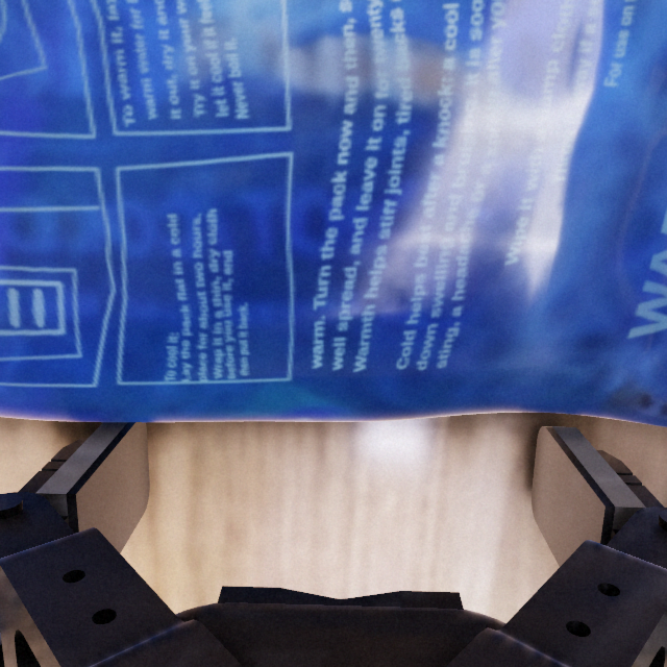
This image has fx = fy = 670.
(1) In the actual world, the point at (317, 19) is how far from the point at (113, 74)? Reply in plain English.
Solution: The distance is about 3.6 centimeters.
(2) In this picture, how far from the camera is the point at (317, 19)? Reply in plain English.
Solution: Approximately 11.2 centimeters.
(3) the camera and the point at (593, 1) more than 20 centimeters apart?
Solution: no
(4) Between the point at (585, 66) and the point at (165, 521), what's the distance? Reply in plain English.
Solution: Around 12.5 centimeters.
